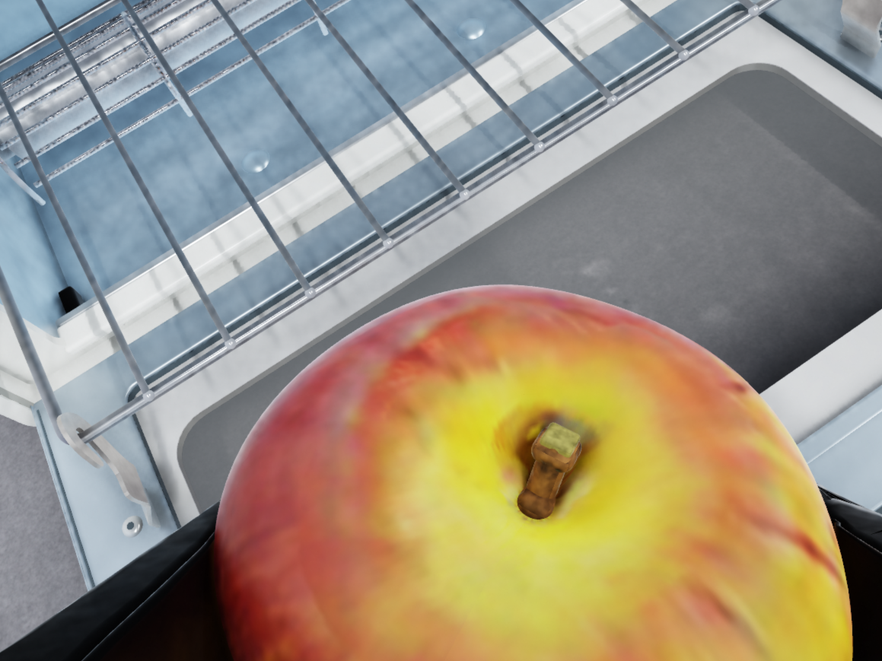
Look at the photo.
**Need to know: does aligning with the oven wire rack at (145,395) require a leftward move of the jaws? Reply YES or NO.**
YES

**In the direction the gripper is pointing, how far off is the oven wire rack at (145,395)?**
7 centimetres.

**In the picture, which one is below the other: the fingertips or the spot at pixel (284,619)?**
The spot at pixel (284,619).

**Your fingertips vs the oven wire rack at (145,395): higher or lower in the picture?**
Lower.

